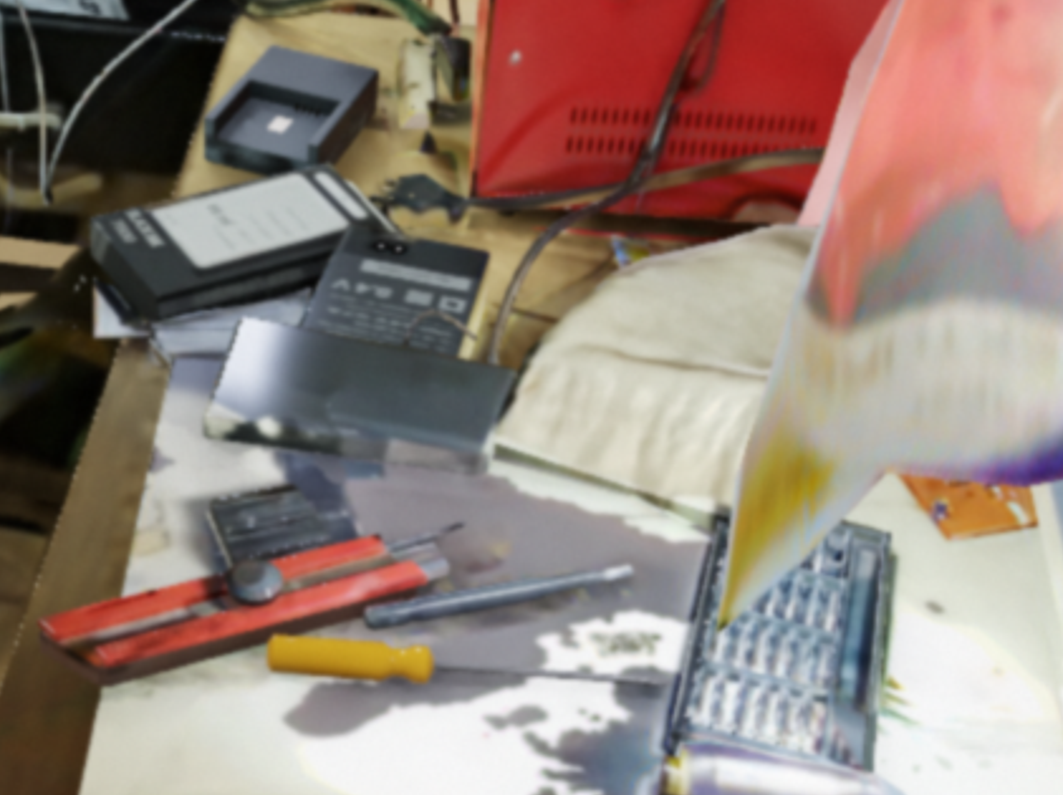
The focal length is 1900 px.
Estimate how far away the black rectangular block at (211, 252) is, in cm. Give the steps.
Actual size ≈ 14.3 cm
Edge pixels: (109, 276), (383, 212)
Size in the image = √((383 - 109)² + (276 - 212)²) = 281 px
Depth = focal length × actual size / size in the image = 1900 × 14.3 / 281 = 96.7 cm
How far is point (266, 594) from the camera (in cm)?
66.9
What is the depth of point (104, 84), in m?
1.303
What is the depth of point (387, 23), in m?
1.143
